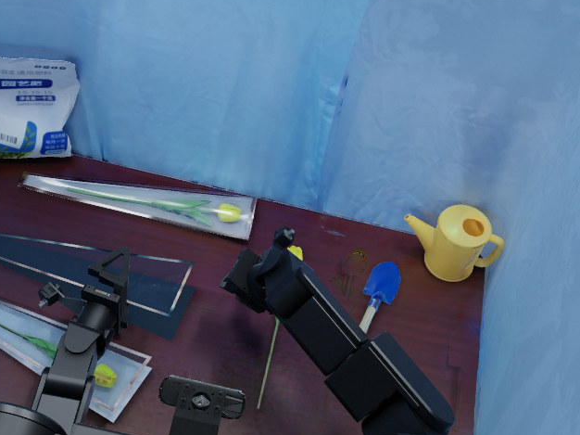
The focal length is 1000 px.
Please report the distance between the lens and the white fertilizer bag at (31, 96). (Unit: m) -> It's 1.86 m away.
From the viewpoint of this shot, is the yellow watering can at (460, 247) under 4 m away? -> yes
How far does the blue trowel at (377, 288) lie from the point of view of this shot? (Unit: m) -> Around 1.86 m.
Give me the depth of the spot at (330, 287). (Unit: m) -> I'd estimate 1.85 m.
